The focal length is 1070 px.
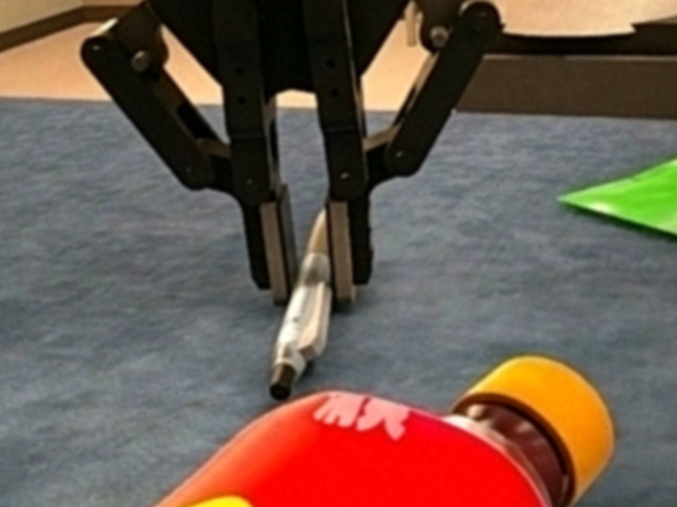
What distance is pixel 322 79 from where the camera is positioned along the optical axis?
31.7 cm

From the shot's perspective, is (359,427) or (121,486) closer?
(359,427)

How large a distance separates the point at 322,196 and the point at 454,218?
6.6 cm

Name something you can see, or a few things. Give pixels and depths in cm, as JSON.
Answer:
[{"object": "grey pen", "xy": [309, 307], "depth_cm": 33.9}]

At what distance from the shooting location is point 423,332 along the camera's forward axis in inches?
13.34

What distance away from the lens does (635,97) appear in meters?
0.65

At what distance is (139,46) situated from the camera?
32.9cm

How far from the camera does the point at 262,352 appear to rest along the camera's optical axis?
335 mm

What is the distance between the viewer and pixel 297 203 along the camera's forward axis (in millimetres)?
458

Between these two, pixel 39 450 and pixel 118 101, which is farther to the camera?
pixel 118 101

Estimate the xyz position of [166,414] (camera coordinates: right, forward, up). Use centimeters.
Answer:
(-5.0, 30.5, -4.6)

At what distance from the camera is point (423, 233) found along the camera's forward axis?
41.4 cm

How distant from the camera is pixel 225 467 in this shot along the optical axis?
0.17 m

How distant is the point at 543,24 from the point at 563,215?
0.27m

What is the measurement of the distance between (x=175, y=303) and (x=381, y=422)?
0.20m

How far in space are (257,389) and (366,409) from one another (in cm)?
13.2

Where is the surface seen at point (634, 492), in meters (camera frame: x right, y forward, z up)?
(0.069, 0.256, -0.056)

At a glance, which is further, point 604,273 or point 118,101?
point 604,273
